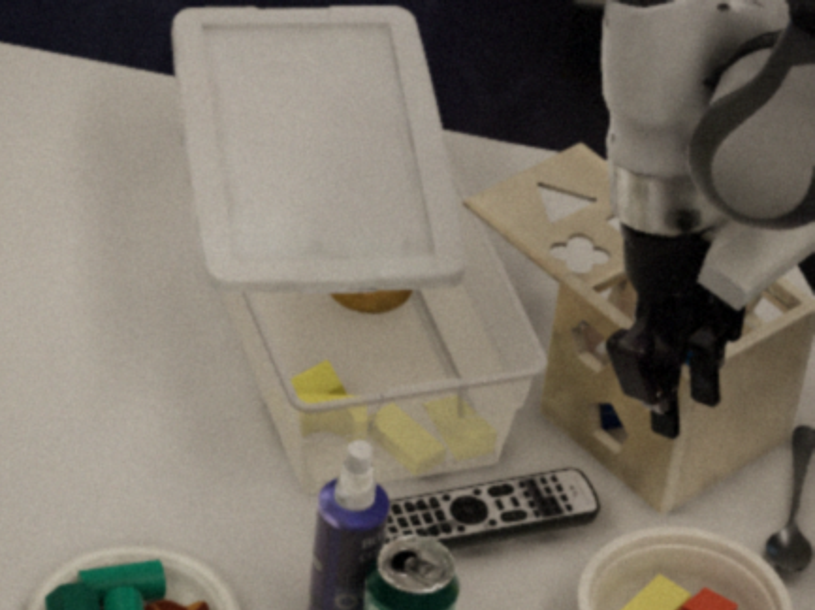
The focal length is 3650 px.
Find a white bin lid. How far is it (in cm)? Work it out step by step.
Position in the image: (271, 117)
Edges: (184, 160), (443, 137)
Apparent span = sqrt((443 - 184)^2 + (160 - 137)^2) = 260 px
True span: about 20.6 cm
Distance = focal length * true span / apparent span = 3650 * 20.6 / 260 = 289.2 cm
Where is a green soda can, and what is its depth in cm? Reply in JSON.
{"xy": [405, 605], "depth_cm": 250.7}
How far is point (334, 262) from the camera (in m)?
2.736
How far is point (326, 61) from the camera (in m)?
2.922
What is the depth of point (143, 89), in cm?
307.1
